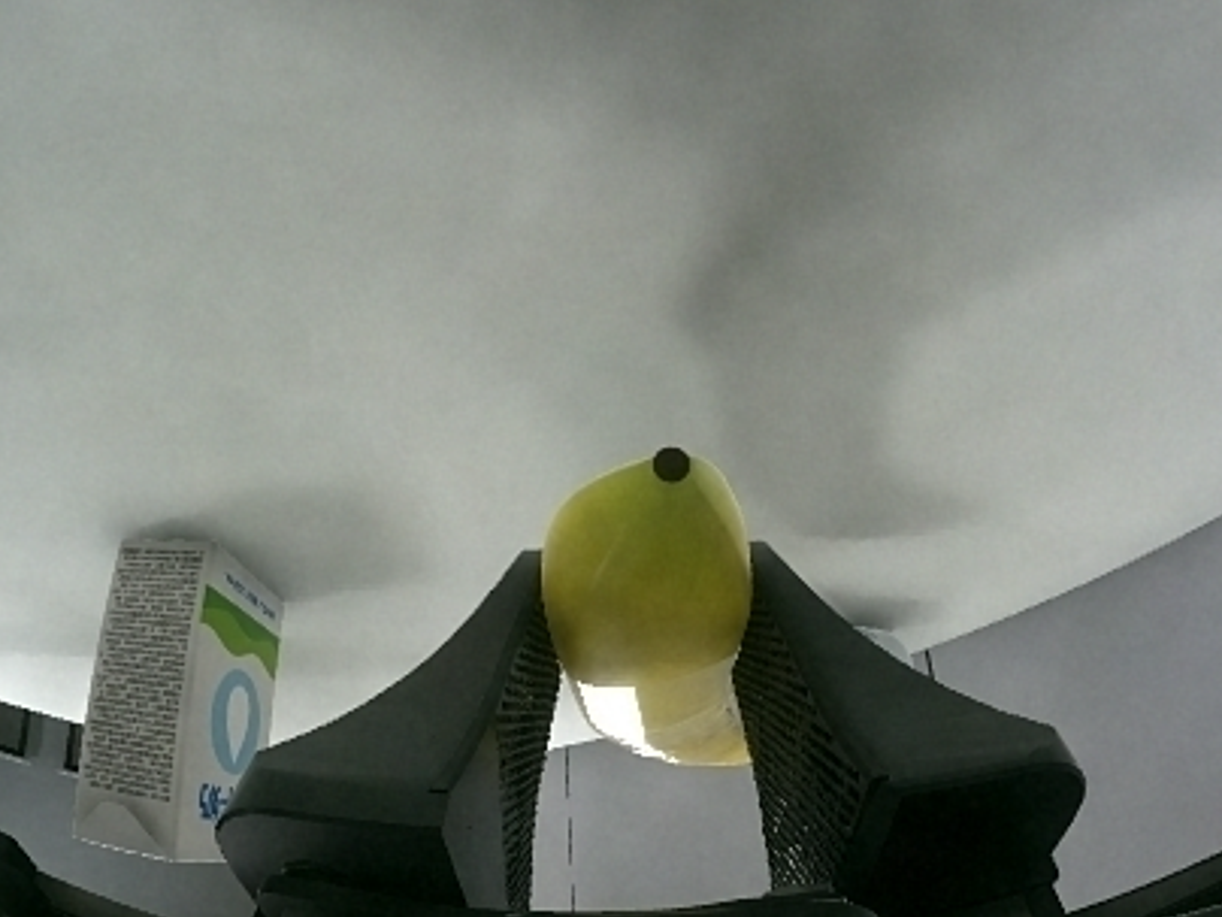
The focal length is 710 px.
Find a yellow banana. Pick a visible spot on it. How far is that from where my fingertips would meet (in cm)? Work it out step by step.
Where the fingertips would meet: pixel (644, 589), depth: about 12.2 cm
Yellow banana: pixel (685, 555), depth: about 8.0 cm
Forward = object depth - fingertip depth = 8.0 - 12.2 = -4.2 cm
Right of the fingertips: about 0.3 cm
Down from the fingertips: about -1.5 cm
Distance = sqrt(forward^2 + right^2 + down^2) = sqrt((-4.2)^2 + 0.3^2 + (-1.5)^2) = 4.5 cm
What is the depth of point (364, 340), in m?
0.133
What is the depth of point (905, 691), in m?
0.068
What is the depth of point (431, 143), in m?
0.098
